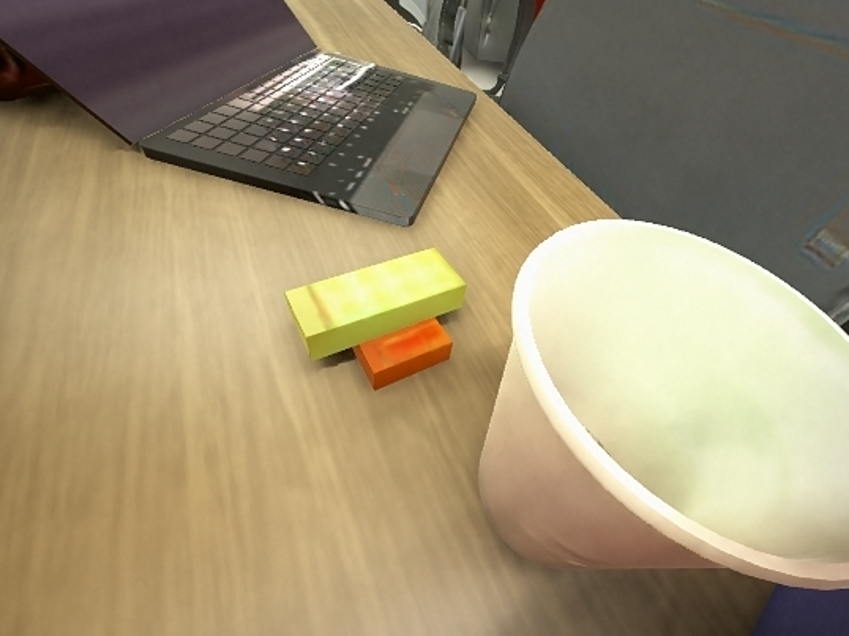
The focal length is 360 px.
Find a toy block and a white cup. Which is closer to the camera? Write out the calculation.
Toy block: pixel (396, 299), depth ≈ 17.5 cm
White cup: pixel (718, 431), depth ≈ 12.7 cm
Compare the depths: 12.7 < 17.5
Closer: white cup
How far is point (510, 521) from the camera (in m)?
0.128
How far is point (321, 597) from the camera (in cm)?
12.8
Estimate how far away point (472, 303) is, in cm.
23.2
